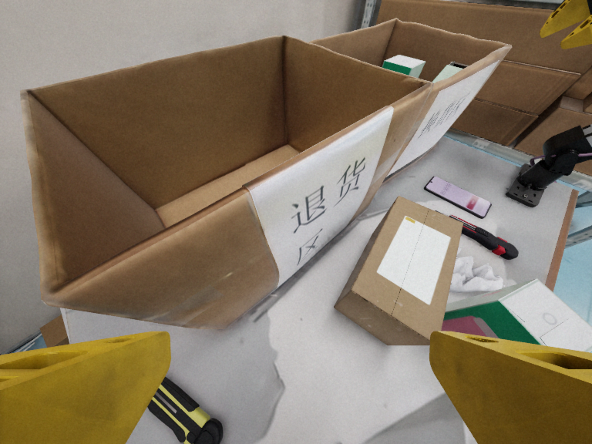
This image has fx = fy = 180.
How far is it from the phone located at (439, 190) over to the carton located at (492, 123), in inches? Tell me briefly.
Around 28.7 inches.

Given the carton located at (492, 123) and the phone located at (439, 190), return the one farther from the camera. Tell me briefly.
Farther: the carton

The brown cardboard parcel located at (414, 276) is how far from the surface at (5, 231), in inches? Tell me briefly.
~50.6 inches

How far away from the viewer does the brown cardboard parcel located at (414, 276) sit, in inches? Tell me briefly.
Looks like 10.1 inches.

